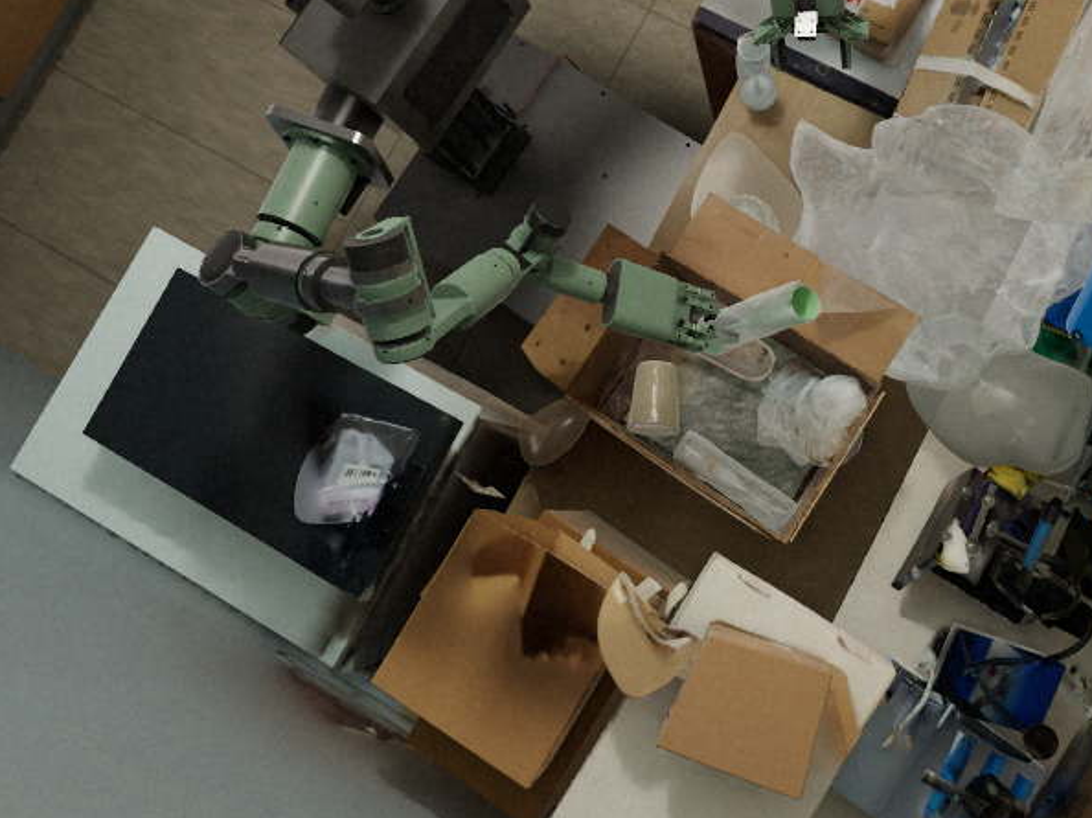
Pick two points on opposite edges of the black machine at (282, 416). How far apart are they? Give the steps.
Physical size ≈ 32.0 cm
Opposite edges: (224, 519), (323, 346)
Size in pixels = √((323 - 224)² + (519 - 346)²) = 199 px
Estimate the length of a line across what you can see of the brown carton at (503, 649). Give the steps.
Physical size ≈ 29.5 cm
Opposite edges: (448, 735), (574, 540)
Size in pixels = √((574 - 448)² + (735 - 540)²) = 232 px
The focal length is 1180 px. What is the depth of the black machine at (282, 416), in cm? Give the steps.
Depth = focal length · physical size / size in pixels = 1180 · 32.0 / 199 = 189.7 cm
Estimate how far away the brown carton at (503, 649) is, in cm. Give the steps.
Depth = focal length · physical size / size in pixels = 1180 · 29.5 / 232 = 150.0 cm
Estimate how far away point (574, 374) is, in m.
1.79
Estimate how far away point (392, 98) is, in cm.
155.8
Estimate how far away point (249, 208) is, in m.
3.07
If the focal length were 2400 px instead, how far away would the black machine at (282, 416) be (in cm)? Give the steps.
Depth = focal length · physical size / size in pixels = 2400 · 32.0 / 199 = 385.9 cm
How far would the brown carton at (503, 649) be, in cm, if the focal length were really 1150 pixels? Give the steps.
Depth = focal length · physical size / size in pixels = 1150 · 29.5 / 232 = 146.2 cm
